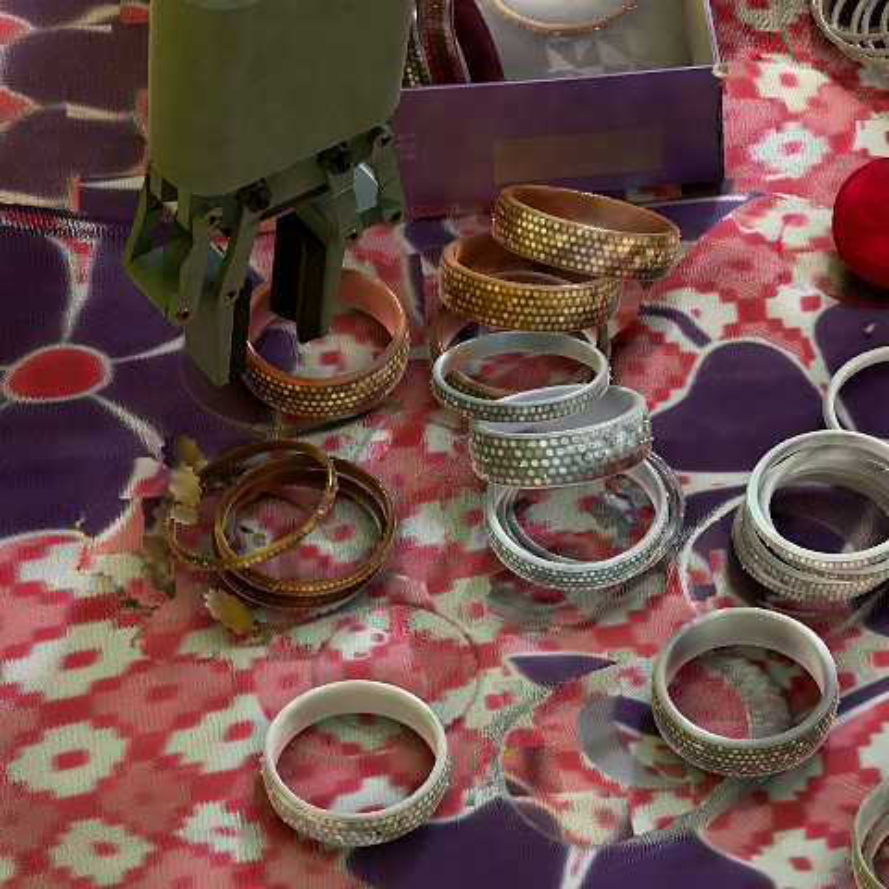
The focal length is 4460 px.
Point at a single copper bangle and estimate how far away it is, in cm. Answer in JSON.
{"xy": [267, 380], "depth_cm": 165.6}
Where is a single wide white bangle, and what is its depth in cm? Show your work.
Position in the image: (373, 830)
Endpoints: (265, 781), (448, 744)
Apparent size = √((448 − 265)² + (781 − 744)²) = 187 px
Physical size ≈ 6.4 cm
Depth = focal length × physical size ÷ apparent size = 4460 × 6.4 ÷ 187 = 152.6 cm
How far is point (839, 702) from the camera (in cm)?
156.9
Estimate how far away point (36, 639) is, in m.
1.59
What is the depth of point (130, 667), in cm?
158.0
